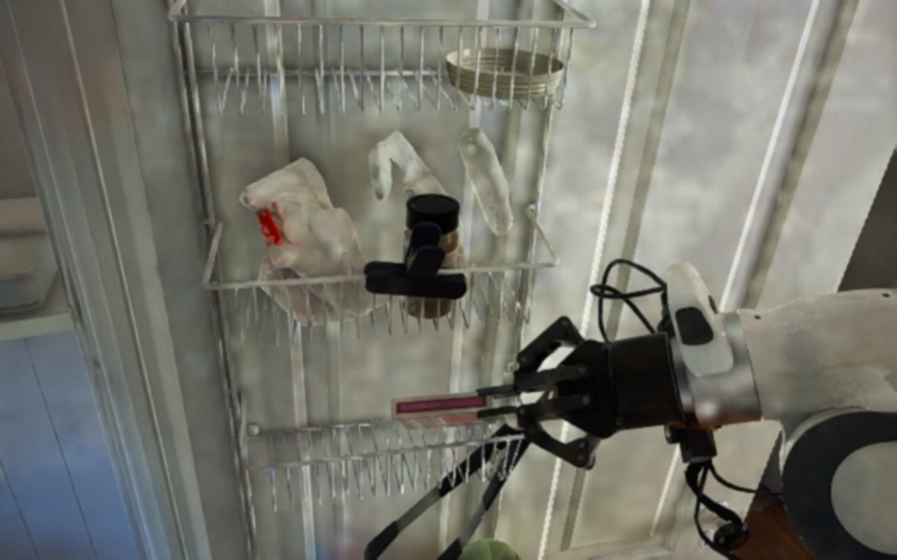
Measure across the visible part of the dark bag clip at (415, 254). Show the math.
Actual size ~ 6.2 cm
Edges: (413, 296), (418, 222)
Size in the image = sqrt((418 - 413)**2 + (296 - 222)**2) = 74 px
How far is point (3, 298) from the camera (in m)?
0.652
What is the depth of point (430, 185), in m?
0.597
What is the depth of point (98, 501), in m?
1.144
